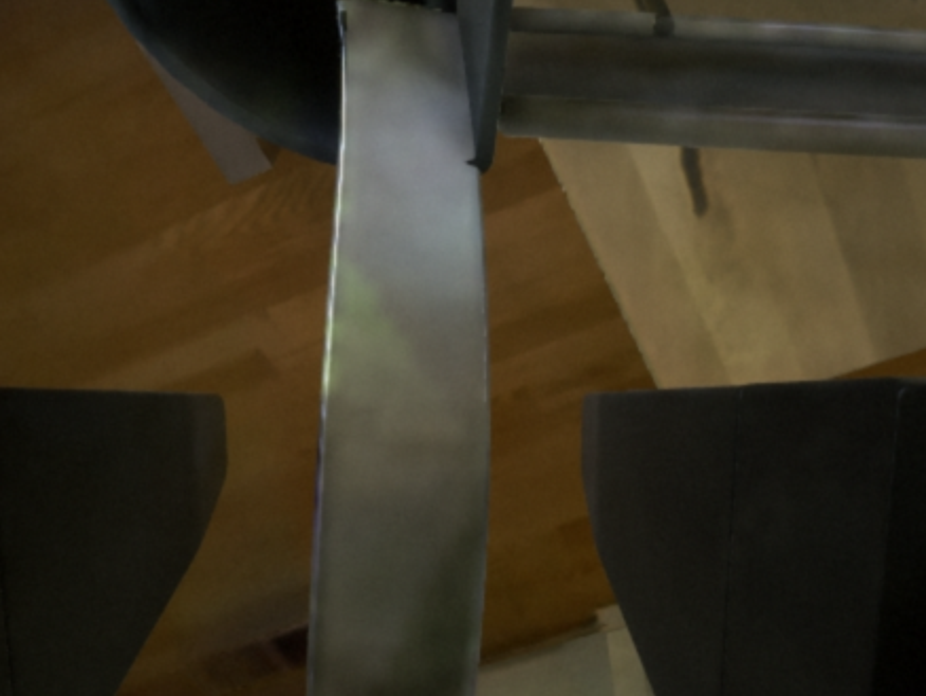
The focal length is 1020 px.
(1) Does the point at (908, 155) appear on the left or right relative to the tool tip?
Solution: right
(2) For the fingers to point straight at the knife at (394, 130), how much horizontal and vertical travel is needed, in millimetres?
Solution: 2mm to the left, 35mm up
(3) how much further does the gripper need to advance to be level with the knife
I need it in millimetres.
Solution: 12mm
(4) Tell me whether the jaws would still fall short of the point at (908, 155) once pushed 20mm along their axis.
Solution: yes
